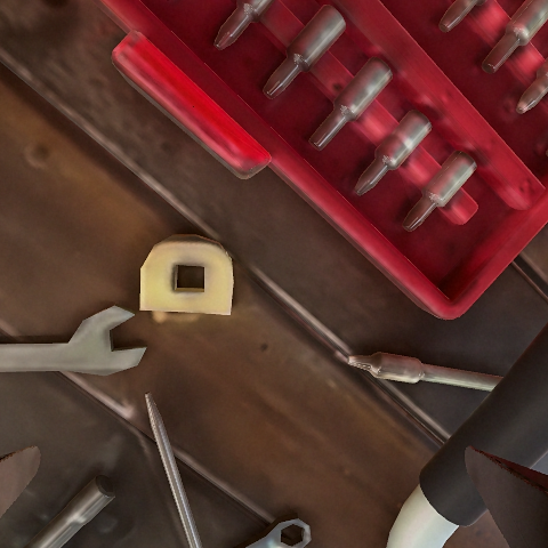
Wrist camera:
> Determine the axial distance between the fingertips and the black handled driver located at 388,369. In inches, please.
3.3 inches
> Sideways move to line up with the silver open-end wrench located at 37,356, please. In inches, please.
3.4 inches left
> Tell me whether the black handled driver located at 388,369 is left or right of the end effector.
right
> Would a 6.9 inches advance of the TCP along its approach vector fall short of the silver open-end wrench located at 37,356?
no
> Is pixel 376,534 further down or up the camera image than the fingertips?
down
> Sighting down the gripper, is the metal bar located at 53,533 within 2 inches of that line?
no
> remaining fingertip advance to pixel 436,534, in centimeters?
7.2 centimeters
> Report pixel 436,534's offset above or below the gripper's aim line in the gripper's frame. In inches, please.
2.7 inches down
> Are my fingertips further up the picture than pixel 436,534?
yes
